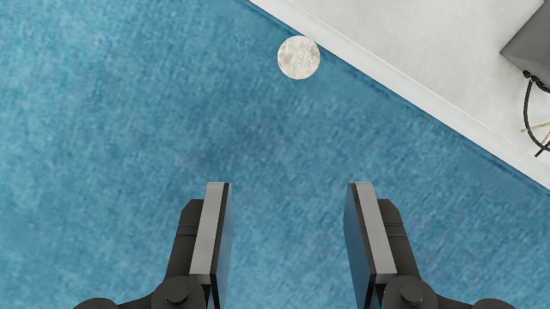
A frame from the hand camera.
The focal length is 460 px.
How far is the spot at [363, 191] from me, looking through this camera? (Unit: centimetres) approx. 13.7 centimeters
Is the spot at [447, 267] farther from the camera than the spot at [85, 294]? no
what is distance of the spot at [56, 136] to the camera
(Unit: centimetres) approx. 32.8 centimeters
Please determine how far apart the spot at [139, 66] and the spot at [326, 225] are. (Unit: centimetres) approx. 16.1 centimeters
